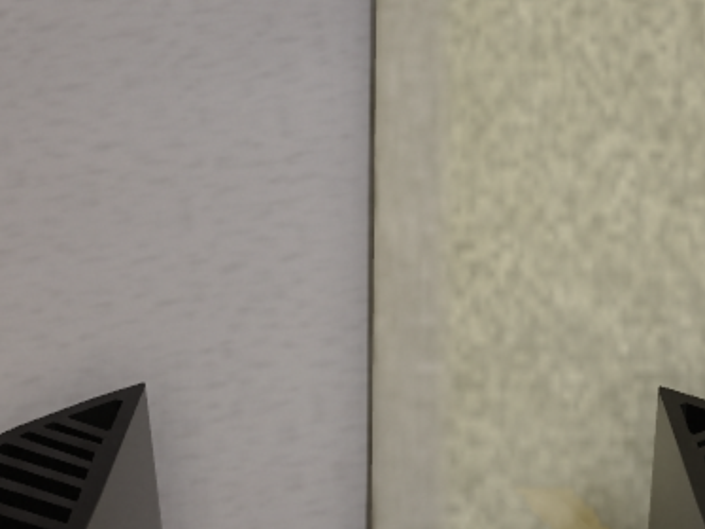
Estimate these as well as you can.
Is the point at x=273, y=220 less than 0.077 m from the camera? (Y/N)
N

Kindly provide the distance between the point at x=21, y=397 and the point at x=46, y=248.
around 0.017 m

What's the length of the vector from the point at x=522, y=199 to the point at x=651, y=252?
around 0.015 m

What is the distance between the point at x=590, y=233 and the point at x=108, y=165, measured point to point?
around 0.055 m

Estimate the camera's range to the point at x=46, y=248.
around 0.174 m

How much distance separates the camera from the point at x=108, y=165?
around 0.175 m

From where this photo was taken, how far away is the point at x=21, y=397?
around 0.171 m

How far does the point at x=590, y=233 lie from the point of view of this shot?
around 0.166 m

